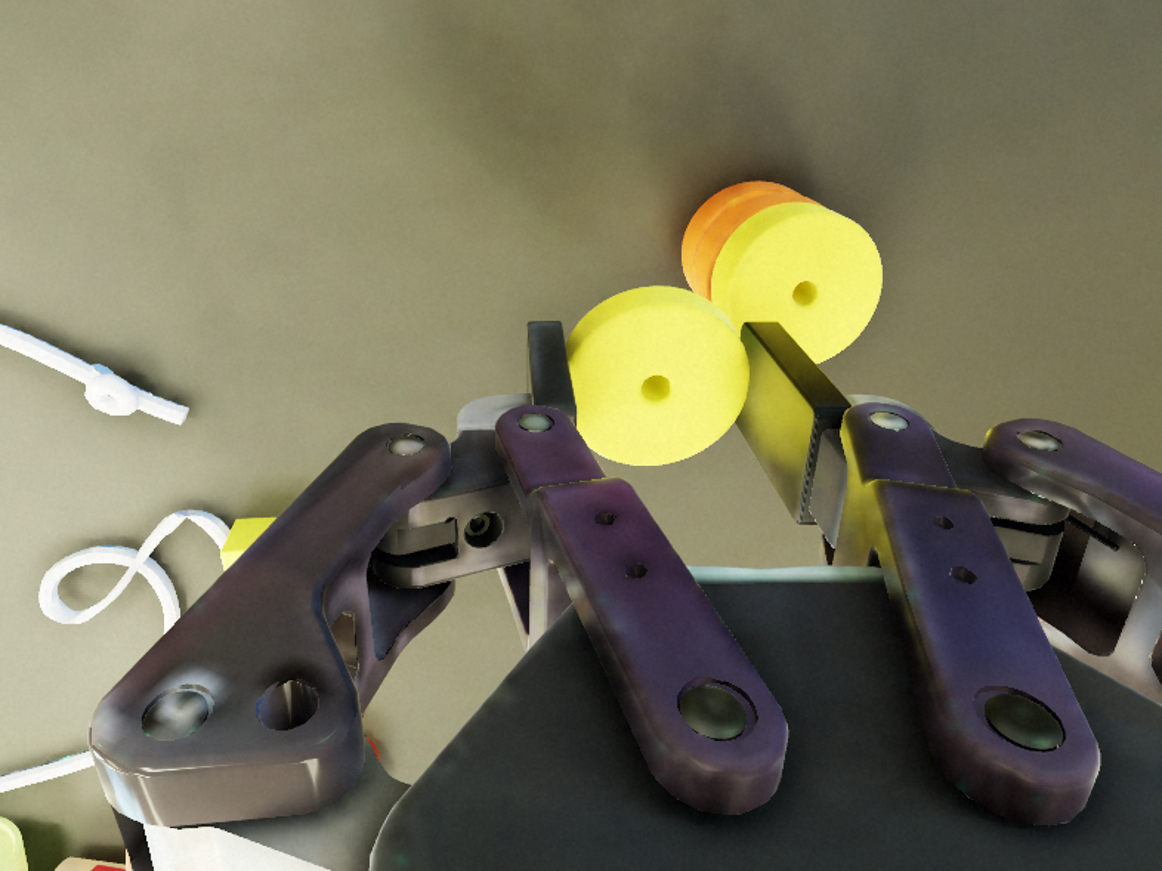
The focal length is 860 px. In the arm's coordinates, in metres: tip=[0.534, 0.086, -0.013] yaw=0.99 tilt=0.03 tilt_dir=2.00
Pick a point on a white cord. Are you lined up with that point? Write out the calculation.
White cord: at (111, 386)
Spot straight below the gripper: (611, 280)
Gap right in the picture ≈ -0.125 m
Gap up in the picture ≈ -0.023 m
Picture right, in the arm's axes = (cos(yaw), sin(yaw)) = (cos(0.99), sin(0.99)) = (0.549, 0.836)
Picture up, in the arm's axes = (-sin(yaw), cos(yaw)) = (-0.836, 0.549)
Move = gap right × picture right + gap up × picture up = -0.125 × (0.549, 0.836) + (-0.023) × (-0.836, 0.549) = (-0.049, -0.117) m
New position = tip + move = (0.534, 0.086) + (-0.049, -0.117) = (0.485, -0.031) m
Distance to move = √((-0.049)² + (-0.117)²) = 0.127 m
Lined up (within 0.02 m)? 0.127 ≥ 0.02, so no
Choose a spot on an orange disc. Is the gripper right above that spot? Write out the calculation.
Orange disc: at (741, 190)
Spot straight below the gripper: (611, 280)
Gap right in the picture ≈ 0.028 m
Gap up in the picture ≈ 0.024 m
Picture right, in the arm's axes = (cos(yaw), sin(yaw)) = (cos(0.99), sin(0.99)) = (0.549, 0.836)
Picture up, in the arm's axes = (-sin(yaw), cos(yaw)) = (-0.836, 0.549)
Move = gap right × picture right + gap up × picture up = 0.028 × (0.549, 0.836) + 0.024 × (-0.836, 0.549) = (-0.005, 0.037) m
New position = tip + move = (0.534, 0.086) + (-0.005, 0.037) = (0.529, 0.123) m
Distance to move = √((-0.005)² + 0.037²) = 0.037 m
Lined up (within 0.02 m)? 0.037 ≥ 0.02, so no
